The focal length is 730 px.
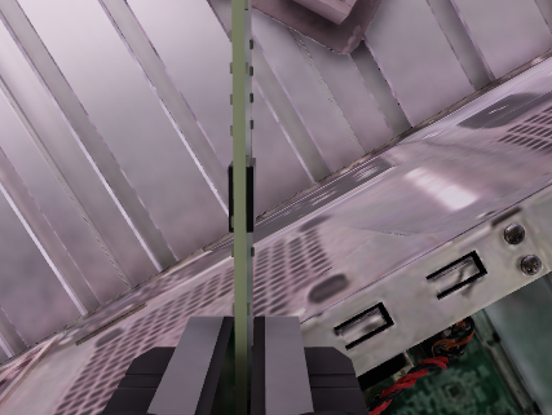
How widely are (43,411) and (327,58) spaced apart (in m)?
0.184

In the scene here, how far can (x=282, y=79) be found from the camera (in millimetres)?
315

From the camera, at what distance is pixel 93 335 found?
27.7 cm

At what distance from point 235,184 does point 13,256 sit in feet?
0.854

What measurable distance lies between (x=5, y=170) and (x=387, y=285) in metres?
0.231

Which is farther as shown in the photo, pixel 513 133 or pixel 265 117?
pixel 265 117

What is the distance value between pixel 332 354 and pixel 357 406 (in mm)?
17

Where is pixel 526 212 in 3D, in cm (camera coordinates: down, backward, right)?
(0.1, -14.9, 5.2)

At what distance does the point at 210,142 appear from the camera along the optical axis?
0.320m

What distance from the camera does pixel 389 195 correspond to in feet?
0.740

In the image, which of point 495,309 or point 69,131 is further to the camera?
point 69,131

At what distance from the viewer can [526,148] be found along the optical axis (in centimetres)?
19.0

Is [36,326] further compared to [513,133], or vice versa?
[36,326]

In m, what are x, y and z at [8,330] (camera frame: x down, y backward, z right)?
(0.057, -0.340, -0.125)

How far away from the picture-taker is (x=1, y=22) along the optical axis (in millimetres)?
311

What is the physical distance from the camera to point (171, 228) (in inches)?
12.80

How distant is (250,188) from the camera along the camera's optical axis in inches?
3.83
